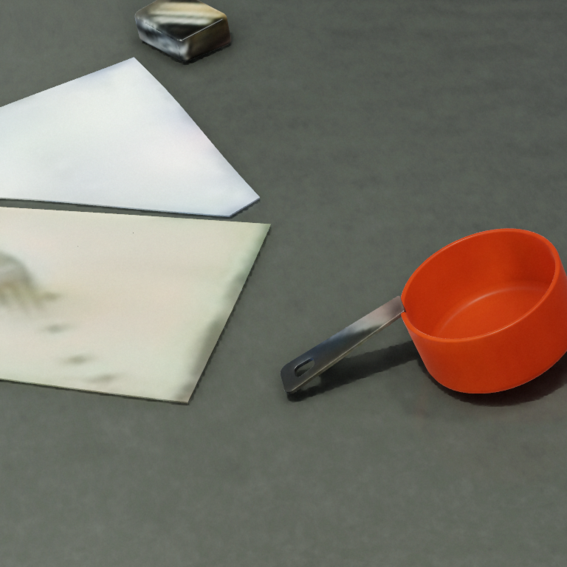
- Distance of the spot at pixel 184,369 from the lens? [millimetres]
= 945
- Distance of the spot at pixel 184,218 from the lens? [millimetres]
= 1034
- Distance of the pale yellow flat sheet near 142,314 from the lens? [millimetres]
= 980
